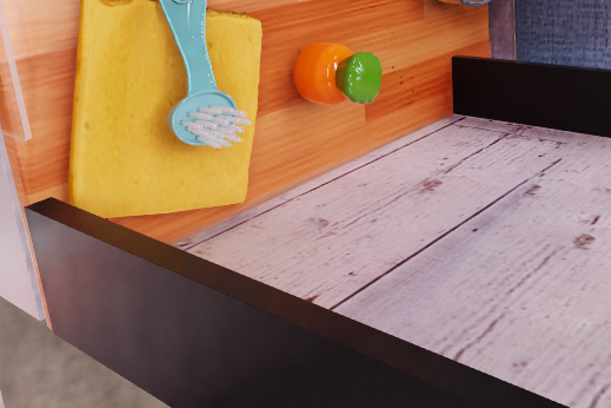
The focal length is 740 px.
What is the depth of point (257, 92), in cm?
44.0
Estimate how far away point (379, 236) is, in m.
0.40
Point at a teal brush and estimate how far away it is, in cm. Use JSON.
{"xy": [185, 21], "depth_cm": 39.0}
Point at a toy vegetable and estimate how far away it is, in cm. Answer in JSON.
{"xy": [333, 79], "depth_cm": 45.2}
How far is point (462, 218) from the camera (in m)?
0.42
